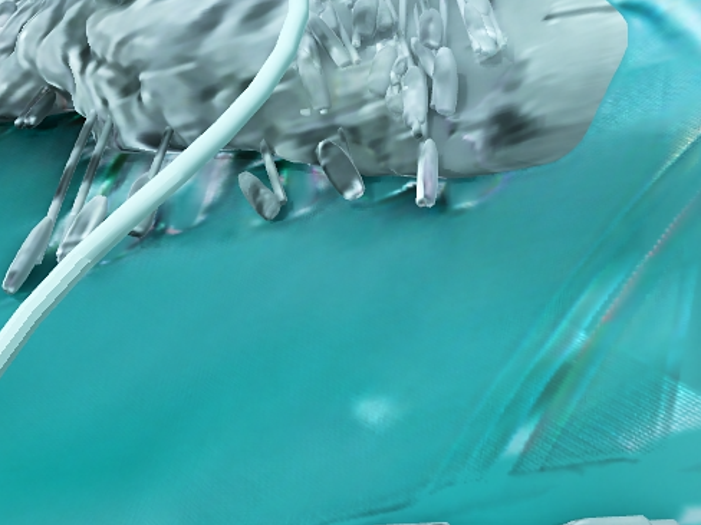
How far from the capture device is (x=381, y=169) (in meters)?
0.492

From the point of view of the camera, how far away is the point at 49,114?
0.522m

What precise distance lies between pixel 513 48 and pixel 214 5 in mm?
184

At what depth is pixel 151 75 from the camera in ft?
1.639

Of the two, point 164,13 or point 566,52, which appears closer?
point 164,13

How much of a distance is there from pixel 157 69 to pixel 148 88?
0.012 meters

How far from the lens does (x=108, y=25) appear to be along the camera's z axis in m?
0.515

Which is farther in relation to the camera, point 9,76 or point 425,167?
point 9,76

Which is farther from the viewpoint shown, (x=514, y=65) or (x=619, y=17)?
(x=619, y=17)

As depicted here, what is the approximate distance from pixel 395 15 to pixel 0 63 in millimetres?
236

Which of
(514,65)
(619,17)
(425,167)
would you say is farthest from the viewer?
(619,17)

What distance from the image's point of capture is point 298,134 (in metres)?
0.501

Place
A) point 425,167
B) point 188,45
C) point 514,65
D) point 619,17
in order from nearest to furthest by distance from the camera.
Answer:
point 425,167 → point 188,45 → point 514,65 → point 619,17

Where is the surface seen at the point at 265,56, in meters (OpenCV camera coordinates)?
(-0.049, -0.118, 0.519)

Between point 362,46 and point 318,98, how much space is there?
5.5cm

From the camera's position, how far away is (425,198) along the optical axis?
470 millimetres

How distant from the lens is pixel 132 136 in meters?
0.492

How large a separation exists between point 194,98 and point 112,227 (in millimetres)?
201

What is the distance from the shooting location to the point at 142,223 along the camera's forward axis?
452 mm

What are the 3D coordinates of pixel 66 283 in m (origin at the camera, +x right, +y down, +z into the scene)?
(-0.096, 0.007, 0.305)

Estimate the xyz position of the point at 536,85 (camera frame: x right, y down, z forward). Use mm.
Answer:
(111, -106, 541)

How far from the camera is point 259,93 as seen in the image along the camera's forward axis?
35.8 cm

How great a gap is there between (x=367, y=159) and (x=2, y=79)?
214 mm
